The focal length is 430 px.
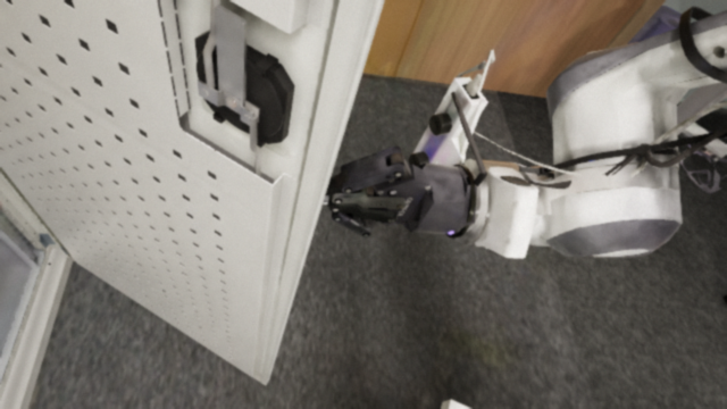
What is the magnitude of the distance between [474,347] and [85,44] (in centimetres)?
124.2

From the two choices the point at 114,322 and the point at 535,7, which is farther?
the point at 535,7

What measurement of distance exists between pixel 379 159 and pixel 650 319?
157.6 cm

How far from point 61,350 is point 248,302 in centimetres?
75.0

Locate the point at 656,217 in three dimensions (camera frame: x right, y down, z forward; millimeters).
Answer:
(226, 10, 332)

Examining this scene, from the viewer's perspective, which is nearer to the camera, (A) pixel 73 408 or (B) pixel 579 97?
(B) pixel 579 97

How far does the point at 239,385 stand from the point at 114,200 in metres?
0.705

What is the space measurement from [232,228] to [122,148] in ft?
0.450

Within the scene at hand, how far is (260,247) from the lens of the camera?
0.448 meters

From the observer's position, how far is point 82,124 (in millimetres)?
443

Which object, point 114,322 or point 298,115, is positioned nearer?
point 298,115

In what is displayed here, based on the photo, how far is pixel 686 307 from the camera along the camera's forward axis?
1579 millimetres

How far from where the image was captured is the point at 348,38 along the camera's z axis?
212mm

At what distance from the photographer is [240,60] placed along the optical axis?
0.260 meters

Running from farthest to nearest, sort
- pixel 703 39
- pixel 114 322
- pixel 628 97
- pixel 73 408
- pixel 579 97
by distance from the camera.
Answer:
1. pixel 114 322
2. pixel 73 408
3. pixel 579 97
4. pixel 628 97
5. pixel 703 39

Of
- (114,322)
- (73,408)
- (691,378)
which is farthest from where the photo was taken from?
(691,378)

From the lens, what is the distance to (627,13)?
5.426 ft

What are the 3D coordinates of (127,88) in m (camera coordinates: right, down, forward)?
(-0.190, -0.094, 0.345)

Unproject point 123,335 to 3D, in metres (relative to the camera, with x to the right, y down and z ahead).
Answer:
(-0.615, 0.336, 1.098)

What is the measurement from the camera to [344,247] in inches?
54.23

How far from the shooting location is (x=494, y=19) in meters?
1.641

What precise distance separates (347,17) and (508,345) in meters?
1.328

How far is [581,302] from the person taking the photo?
148.0 cm
